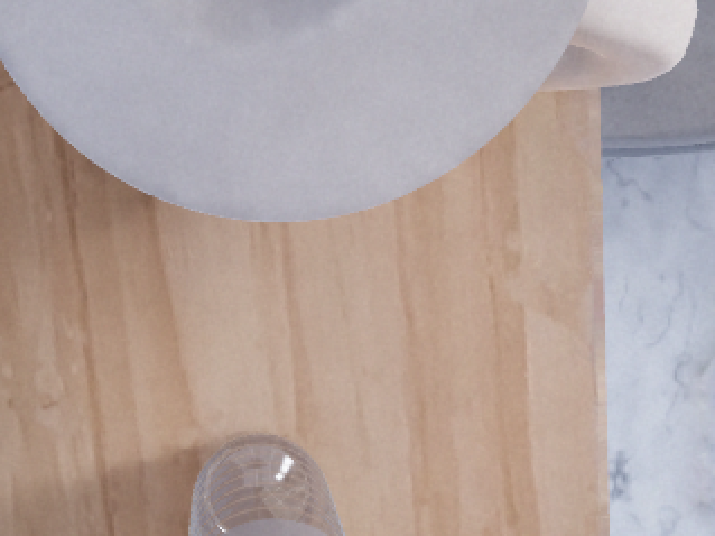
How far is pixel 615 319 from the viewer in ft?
3.899

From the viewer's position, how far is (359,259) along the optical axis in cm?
37.8

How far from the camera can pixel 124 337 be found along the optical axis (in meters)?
0.363

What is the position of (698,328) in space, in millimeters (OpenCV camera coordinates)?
(470, 88, 1210)

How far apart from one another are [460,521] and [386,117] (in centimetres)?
27.1

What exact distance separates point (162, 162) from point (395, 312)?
0.217 m

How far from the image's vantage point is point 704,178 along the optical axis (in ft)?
3.897

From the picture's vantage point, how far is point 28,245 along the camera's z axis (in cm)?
35.1

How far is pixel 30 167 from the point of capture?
1.142 ft

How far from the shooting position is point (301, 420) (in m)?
0.381

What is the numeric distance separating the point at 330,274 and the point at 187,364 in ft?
0.264

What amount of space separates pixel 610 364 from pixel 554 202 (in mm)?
862

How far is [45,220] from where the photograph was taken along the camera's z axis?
352 mm

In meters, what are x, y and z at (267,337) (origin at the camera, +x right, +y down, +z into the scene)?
(-0.043, 0.033, 0.374)

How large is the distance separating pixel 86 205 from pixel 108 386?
0.087m

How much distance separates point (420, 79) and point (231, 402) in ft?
0.757

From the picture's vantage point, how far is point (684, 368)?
1213 millimetres

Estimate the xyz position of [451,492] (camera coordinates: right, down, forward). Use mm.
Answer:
(45, 111, 397)
